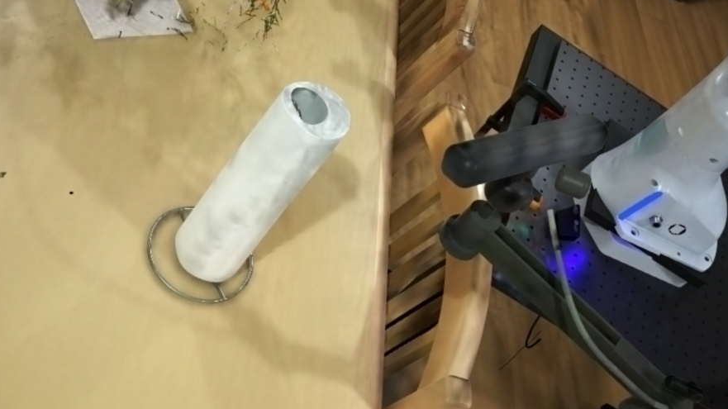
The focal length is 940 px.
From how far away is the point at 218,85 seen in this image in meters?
1.247

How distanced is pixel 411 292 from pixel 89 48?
20.27 inches

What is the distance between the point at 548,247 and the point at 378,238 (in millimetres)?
244

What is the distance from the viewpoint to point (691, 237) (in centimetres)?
132.6

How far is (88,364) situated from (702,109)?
804mm

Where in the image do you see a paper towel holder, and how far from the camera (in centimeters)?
[153,230], 107.6 centimeters

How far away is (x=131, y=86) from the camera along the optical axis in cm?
118.1

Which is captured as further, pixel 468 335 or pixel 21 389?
pixel 468 335

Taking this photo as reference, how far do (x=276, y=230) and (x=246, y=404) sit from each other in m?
0.234

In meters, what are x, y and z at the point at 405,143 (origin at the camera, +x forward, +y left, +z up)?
(1.341, -0.059, 0.087)

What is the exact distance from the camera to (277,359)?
106.8 cm

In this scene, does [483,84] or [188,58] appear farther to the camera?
[483,84]

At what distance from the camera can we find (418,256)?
1.260 meters

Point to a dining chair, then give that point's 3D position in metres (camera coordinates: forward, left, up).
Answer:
(467, 314), at (1.091, -0.120, -0.127)

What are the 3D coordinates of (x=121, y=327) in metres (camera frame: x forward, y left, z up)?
(1.003, 0.258, -0.131)

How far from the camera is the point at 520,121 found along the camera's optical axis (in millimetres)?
1452

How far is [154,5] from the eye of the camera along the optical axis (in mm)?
1268

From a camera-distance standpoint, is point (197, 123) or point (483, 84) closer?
point (197, 123)

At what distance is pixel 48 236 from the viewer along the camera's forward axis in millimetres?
1020
